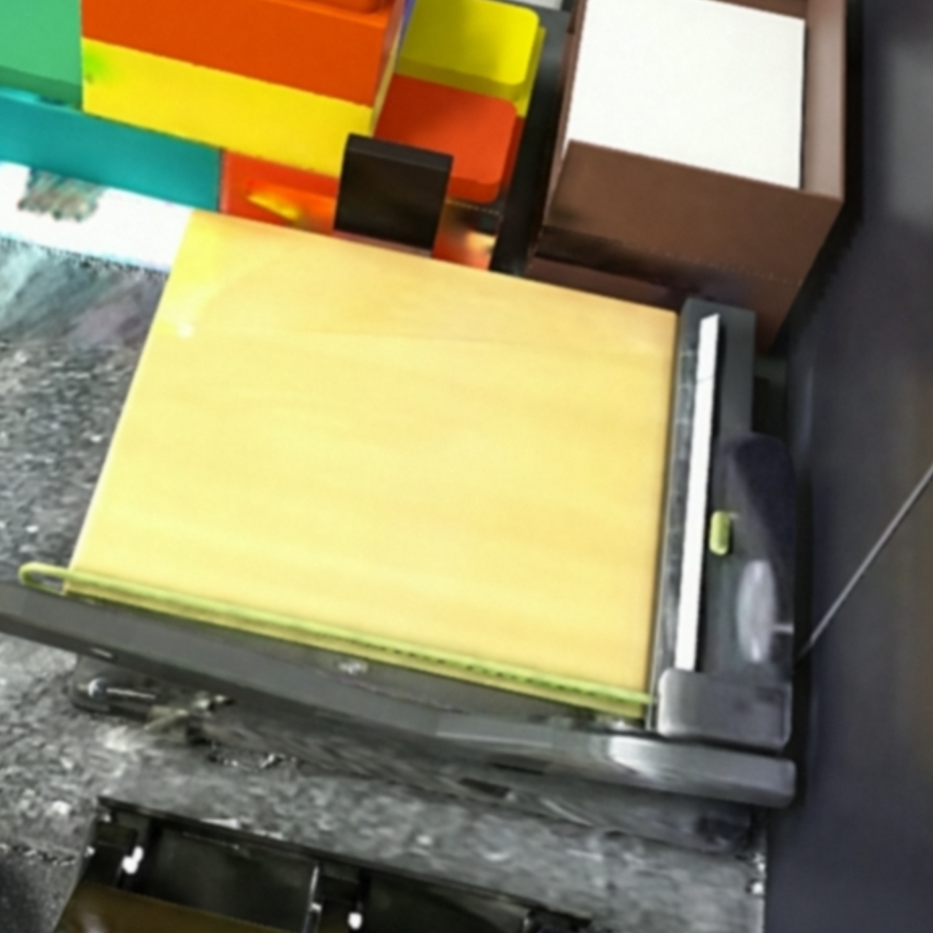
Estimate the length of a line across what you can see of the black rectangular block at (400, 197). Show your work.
True size ≈ 6.6 cm
Edge pixels: (338, 184), (443, 207)
Size in pixels = √((443 - 338)² + (207 - 184)²) = 107 px
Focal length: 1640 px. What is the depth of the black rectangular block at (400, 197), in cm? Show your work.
Depth = focal length × true size / size in pixels = 1640 × 6.6 / 107 = 101.2 cm
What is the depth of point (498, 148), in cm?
105.3
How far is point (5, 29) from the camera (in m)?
1.066
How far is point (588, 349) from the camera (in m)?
1.002
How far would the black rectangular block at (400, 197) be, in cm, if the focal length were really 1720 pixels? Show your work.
Depth = focal length × true size / size in pixels = 1720 × 6.6 / 107 = 106.1 cm
